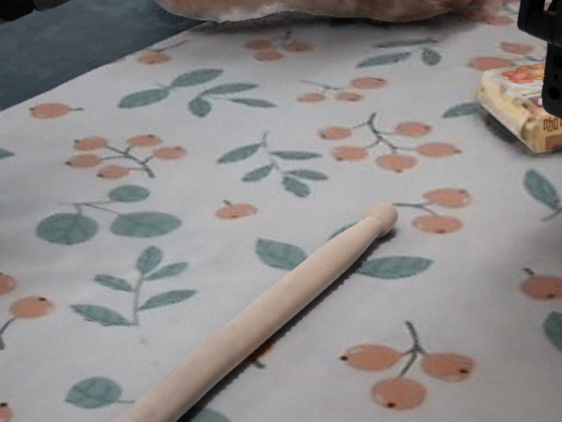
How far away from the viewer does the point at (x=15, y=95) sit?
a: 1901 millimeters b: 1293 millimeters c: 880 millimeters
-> c
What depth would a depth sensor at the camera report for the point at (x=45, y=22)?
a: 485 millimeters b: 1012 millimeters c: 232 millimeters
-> b
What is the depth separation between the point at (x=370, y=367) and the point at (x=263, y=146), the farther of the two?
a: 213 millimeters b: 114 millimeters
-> a
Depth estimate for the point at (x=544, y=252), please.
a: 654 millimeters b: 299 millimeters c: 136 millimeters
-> a
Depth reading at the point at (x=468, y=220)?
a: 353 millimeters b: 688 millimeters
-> b
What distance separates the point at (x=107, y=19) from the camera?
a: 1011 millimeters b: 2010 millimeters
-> a
